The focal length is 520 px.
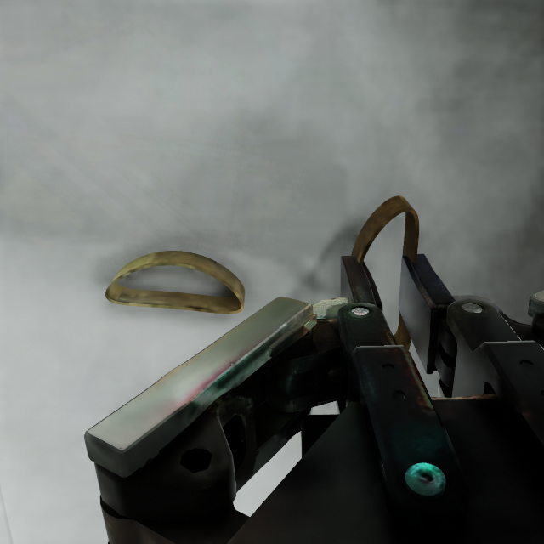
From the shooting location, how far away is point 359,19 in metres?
0.17

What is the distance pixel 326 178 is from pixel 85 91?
89 millimetres

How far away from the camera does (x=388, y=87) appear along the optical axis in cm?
17.6

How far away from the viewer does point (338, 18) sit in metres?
0.17

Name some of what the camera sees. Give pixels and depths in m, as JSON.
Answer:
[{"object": "brown band", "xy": [401, 203], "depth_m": 0.156}]

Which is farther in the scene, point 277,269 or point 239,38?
point 277,269

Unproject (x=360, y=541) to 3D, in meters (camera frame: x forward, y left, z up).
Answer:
(0.070, -0.012, -0.036)

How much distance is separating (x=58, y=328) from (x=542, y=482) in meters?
0.19

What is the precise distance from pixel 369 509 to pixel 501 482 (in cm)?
2.2

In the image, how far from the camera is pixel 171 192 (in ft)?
0.62

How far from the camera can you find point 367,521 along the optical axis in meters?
0.07

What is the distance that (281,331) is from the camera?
0.11 metres

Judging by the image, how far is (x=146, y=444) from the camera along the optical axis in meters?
0.08

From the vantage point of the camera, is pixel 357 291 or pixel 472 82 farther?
pixel 472 82

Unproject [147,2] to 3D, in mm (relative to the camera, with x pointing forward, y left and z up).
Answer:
(165, 40, 86)

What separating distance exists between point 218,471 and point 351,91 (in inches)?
5.43

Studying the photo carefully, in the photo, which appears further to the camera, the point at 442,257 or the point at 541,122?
the point at 442,257

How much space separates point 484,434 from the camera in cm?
8.9
